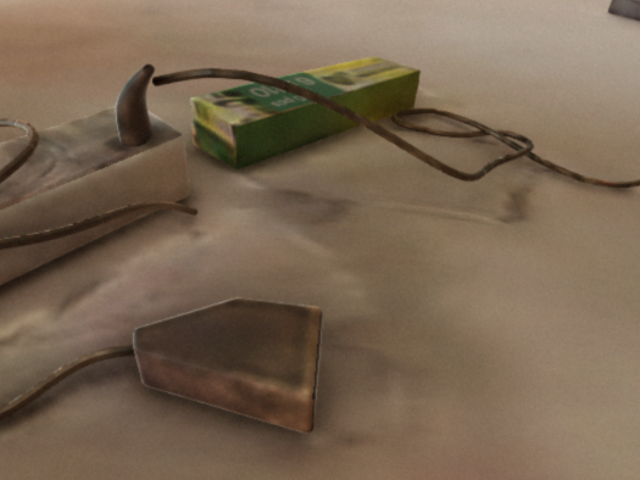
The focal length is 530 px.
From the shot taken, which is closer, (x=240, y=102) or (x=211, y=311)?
(x=211, y=311)

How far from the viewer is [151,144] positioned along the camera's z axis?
0.969 ft

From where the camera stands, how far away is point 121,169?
0.926 ft

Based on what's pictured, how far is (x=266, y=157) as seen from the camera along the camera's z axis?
37.6 centimetres

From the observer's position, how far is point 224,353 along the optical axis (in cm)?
19.8

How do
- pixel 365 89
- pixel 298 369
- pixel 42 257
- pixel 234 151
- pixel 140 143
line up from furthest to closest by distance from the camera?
pixel 365 89 > pixel 234 151 > pixel 140 143 > pixel 42 257 > pixel 298 369

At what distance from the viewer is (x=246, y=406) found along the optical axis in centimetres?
19.8

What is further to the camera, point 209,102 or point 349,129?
point 349,129

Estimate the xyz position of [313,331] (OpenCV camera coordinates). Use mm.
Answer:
(-2, 36, 206)

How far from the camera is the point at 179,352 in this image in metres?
0.198

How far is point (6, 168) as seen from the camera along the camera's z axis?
24.6 cm

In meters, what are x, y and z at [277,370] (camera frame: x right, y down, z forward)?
(-0.015, 0.048, 0.192)

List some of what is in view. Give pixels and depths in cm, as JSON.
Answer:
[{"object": "small dark grey block", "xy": [636, 4], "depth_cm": 86.3}]

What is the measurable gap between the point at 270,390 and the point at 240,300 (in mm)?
46

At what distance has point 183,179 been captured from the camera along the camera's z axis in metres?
0.319

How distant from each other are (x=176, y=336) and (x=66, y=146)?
14.6 centimetres

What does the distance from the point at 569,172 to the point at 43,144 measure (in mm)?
345

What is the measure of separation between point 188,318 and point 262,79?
0.128 meters
